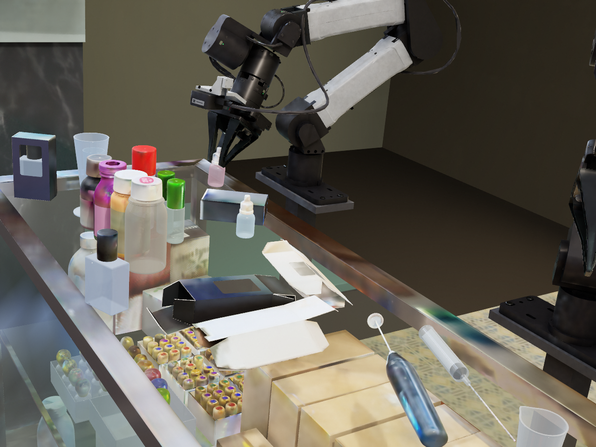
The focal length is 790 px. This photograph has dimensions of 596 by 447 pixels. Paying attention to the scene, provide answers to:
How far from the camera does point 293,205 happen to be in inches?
56.81

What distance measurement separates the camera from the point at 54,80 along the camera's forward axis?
6.476 feet

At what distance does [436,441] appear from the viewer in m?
0.74

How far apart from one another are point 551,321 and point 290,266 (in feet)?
1.10

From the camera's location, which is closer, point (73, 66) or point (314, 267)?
point (314, 267)

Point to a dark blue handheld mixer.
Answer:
(422,414)

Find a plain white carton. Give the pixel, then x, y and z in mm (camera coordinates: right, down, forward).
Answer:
[296,336], at (-1, 128, 896)

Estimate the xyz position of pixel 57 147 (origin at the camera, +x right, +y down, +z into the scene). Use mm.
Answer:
(-619, -196, 2036)

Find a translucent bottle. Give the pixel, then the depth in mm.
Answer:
[141,233], 1027 mm

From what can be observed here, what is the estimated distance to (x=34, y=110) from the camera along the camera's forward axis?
6.470 ft

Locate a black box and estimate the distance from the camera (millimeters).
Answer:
(41,165), 1257 millimeters

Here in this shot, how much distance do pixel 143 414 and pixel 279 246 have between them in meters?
0.40

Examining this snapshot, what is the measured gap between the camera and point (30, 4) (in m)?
1.86

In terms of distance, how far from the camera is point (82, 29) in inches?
76.69

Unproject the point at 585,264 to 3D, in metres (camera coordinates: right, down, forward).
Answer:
(0.231, 0.033, 0.638)

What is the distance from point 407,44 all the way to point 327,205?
0.32 metres

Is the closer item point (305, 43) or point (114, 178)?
point (114, 178)

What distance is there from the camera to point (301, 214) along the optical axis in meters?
1.44

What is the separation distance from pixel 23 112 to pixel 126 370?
1311 mm

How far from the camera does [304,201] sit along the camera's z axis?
1.37 m

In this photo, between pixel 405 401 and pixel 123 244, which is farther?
pixel 123 244
